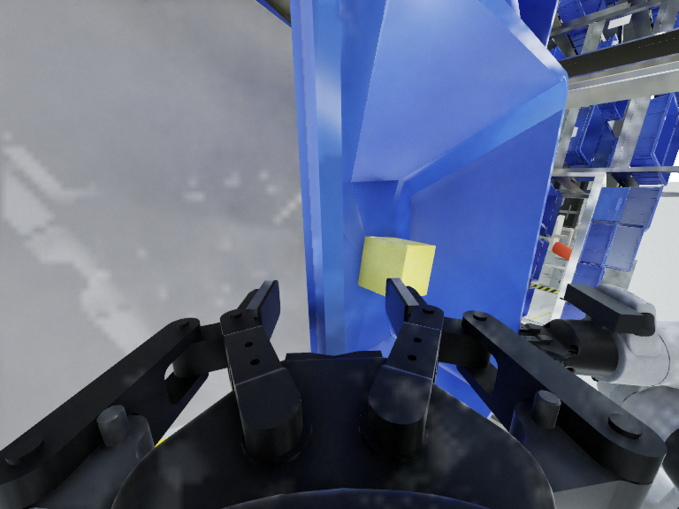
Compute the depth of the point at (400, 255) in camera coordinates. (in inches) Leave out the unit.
10.4
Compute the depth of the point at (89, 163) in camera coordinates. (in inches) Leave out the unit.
9.2
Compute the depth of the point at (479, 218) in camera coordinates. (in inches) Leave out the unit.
13.1
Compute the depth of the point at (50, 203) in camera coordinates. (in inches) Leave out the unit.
8.8
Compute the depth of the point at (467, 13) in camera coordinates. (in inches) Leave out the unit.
5.5
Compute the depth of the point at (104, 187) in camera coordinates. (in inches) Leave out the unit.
9.6
